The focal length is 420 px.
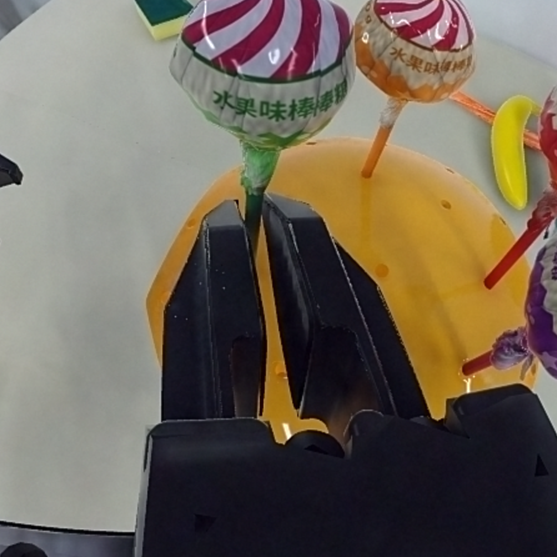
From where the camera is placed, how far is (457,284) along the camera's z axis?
0.12 metres

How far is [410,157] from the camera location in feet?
0.50

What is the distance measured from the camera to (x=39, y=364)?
33.2cm

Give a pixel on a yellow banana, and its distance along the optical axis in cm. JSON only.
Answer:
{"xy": [507, 154], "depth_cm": 37.8}

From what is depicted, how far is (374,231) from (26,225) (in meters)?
0.40

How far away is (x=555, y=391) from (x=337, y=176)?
32.6 centimetres

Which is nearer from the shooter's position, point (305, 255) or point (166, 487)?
point (166, 487)

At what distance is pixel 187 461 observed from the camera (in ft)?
0.09

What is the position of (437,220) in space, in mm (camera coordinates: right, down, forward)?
(52, -18, 129)

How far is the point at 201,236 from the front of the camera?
81 mm

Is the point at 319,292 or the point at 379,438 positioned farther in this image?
the point at 319,292

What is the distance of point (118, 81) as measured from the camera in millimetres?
467

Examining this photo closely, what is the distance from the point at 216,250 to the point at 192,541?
2.01 inches

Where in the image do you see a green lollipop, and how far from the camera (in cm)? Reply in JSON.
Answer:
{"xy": [251, 71], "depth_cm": 4.7}

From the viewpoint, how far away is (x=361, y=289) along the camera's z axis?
0.07 metres

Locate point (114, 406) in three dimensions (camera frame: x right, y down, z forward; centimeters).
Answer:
(-13.3, 10.8, 32.1)

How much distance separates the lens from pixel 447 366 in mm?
112

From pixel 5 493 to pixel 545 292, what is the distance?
15.95 inches

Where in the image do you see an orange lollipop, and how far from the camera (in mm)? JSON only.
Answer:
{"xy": [427, 26], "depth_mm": 64}

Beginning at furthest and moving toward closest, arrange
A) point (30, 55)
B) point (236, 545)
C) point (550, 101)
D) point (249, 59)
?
point (30, 55), point (550, 101), point (249, 59), point (236, 545)
